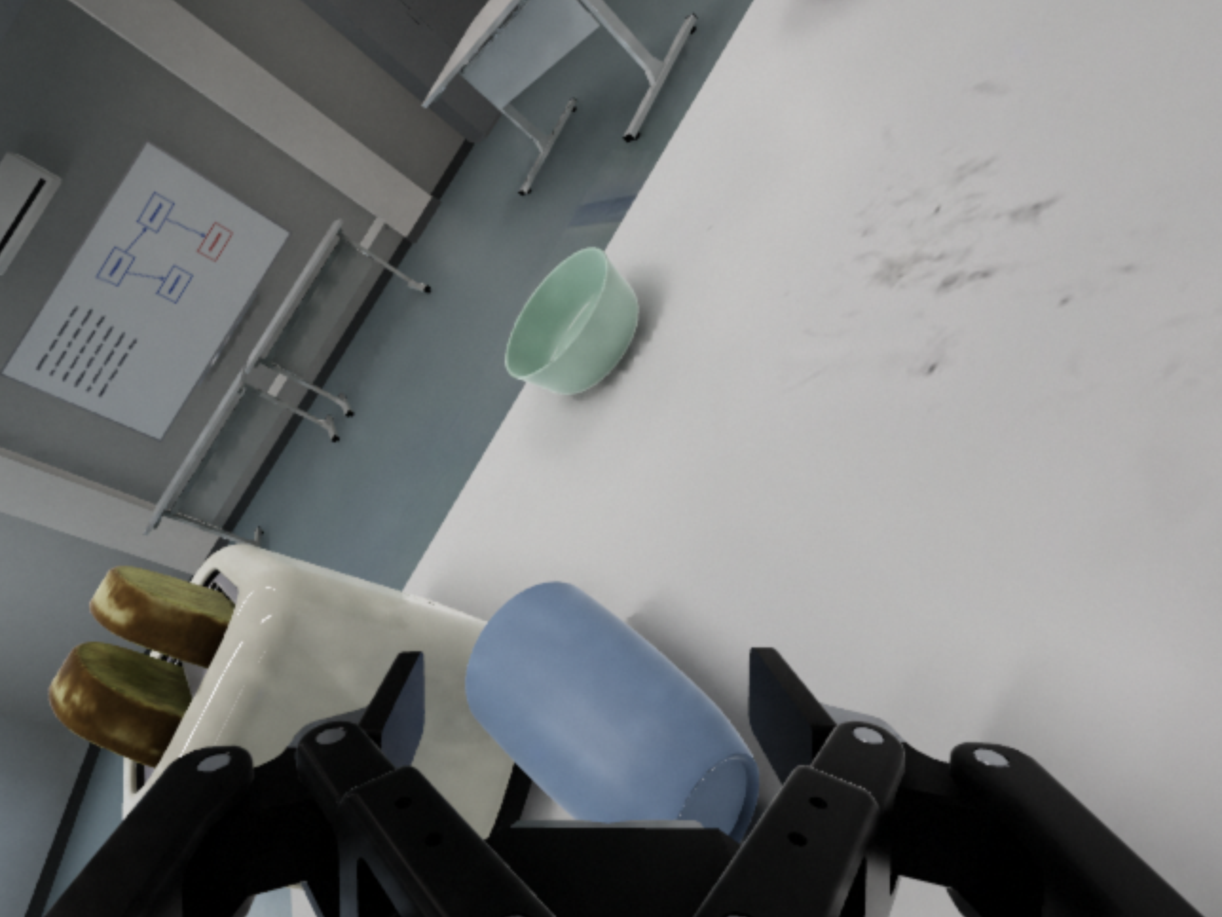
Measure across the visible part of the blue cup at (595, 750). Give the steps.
Real span ≈ 6.6 cm
Opposite edges: (552, 798), (674, 664)
Span in pixels = √((674 − 552)² + (798 − 664)²) = 181 px
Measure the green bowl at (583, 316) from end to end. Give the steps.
Real span ≈ 10.1 cm
Opposite edges: (537, 385), (615, 267)
Span in pixels = √((615 − 537)² + (385 − 267)²) = 141 px
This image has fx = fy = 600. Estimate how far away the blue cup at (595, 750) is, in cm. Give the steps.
Depth = focal length × real span / span in pixels = 600 × 6.6 / 181 = 21.9 cm
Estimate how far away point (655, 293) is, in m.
0.45
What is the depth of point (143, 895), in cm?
7.7
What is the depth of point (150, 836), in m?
0.09
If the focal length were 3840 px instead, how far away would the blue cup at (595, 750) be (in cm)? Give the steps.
Depth = focal length × real span / span in pixels = 3840 × 6.6 / 181 = 140.0 cm
